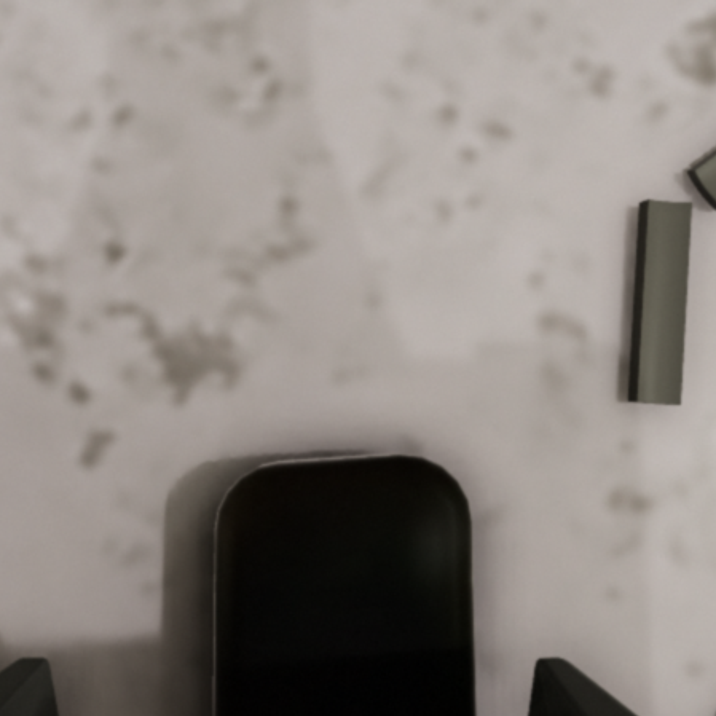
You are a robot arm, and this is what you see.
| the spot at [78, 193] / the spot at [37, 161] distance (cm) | 0.7 |
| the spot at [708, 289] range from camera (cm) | 10.5 |
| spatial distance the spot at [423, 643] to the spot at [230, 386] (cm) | 3.9 |
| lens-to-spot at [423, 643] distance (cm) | 8.7 |
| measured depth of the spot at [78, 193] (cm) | 10.2 |
